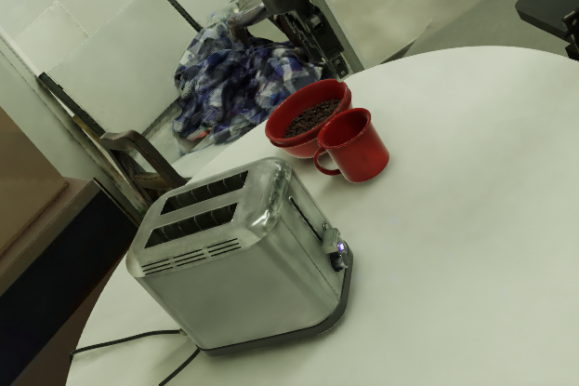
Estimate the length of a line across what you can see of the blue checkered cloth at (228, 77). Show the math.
Real size ≈ 37.5 cm
Edges: (182, 136), (260, 37)
Size in pixels = √((260 − 182)² + (136 − 37)²) = 126 px
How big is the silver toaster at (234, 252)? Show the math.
Real size ≈ 24.7 cm
Edges: (184, 185), (298, 339)
Size in pixels = √((298 − 184)² + (339 − 185)²) = 192 px
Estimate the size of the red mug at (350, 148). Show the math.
Real size ≈ 11.2 cm
Edges: (315, 165), (379, 134)
Size in pixels = √((379 − 315)² + (165 − 134)²) = 71 px
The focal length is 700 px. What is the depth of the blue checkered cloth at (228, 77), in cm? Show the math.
Distance from the camera = focal length × real size ÷ size in pixels = 700 × 37.5 ÷ 126 = 208.3 cm
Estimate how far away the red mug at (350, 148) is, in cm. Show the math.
Distance from the camera = focal length × real size ÷ size in pixels = 700 × 11.2 ÷ 71 = 110.4 cm
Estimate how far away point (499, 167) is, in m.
0.941
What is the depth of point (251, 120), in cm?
182.2
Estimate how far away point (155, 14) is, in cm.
205.8
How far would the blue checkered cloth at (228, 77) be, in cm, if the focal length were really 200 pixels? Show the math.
Distance from the camera = focal length × real size ÷ size in pixels = 200 × 37.5 ÷ 126 = 59.5 cm
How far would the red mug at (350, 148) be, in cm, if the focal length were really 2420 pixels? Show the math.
Distance from the camera = focal length × real size ÷ size in pixels = 2420 × 11.2 ÷ 71 = 381.7 cm
